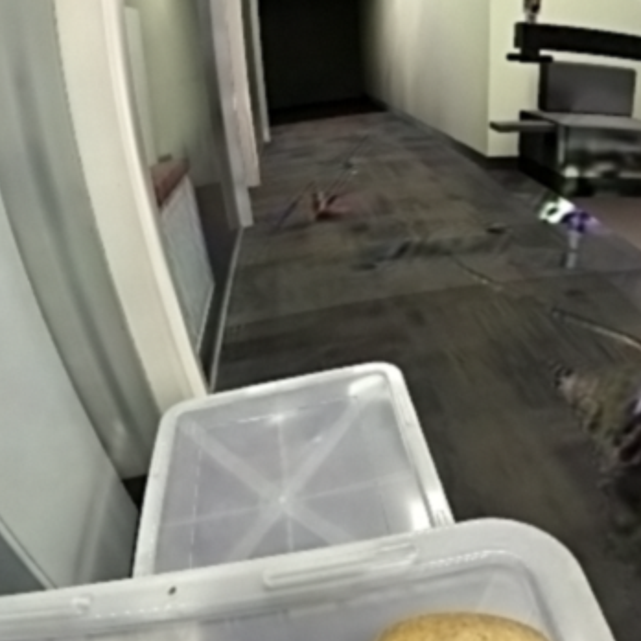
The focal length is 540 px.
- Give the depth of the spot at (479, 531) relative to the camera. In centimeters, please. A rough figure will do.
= 27
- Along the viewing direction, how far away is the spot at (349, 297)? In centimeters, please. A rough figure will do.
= 199
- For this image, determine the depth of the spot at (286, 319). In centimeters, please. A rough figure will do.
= 191
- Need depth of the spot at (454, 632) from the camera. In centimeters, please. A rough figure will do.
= 15
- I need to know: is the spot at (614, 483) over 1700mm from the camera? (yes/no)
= No
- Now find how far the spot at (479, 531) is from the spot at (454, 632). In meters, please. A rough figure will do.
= 0.13
